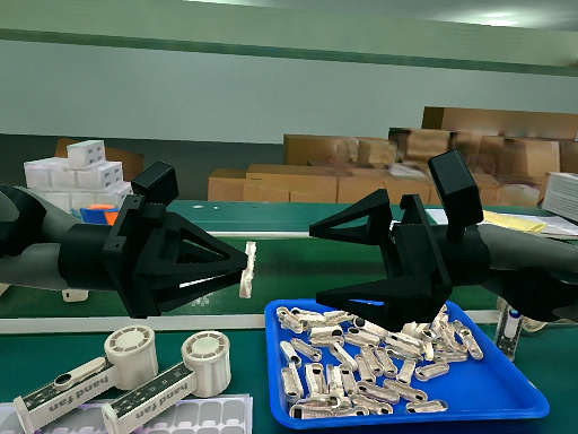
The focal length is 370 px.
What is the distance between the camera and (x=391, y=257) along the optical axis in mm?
349

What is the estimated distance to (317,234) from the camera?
1.171ft

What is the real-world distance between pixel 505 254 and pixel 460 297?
1.580ft

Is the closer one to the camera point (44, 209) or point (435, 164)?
point (435, 164)

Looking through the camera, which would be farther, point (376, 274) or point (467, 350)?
point (376, 274)

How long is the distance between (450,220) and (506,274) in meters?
0.11

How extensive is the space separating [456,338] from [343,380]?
231mm

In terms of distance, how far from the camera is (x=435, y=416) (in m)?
0.41

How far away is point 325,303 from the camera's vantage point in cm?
31.0

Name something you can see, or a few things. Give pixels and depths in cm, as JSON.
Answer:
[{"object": "white handheld fan", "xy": [131, 341], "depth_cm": 46.4}, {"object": "blue tray", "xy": [510, 395], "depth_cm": 48.0}, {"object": "elongated plastic panel", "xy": [246, 275], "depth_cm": 31.0}]

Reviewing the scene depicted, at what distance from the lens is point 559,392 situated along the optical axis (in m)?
0.50

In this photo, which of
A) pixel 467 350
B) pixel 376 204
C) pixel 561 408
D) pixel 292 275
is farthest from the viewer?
pixel 292 275

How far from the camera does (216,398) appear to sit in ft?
1.50

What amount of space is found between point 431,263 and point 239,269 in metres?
0.16

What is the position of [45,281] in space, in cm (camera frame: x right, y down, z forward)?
(-19.1, 5.1, 28.8)

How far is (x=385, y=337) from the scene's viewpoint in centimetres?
55.5

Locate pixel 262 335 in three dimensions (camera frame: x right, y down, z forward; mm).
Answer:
(-43, 189, 588)

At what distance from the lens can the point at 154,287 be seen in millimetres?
287
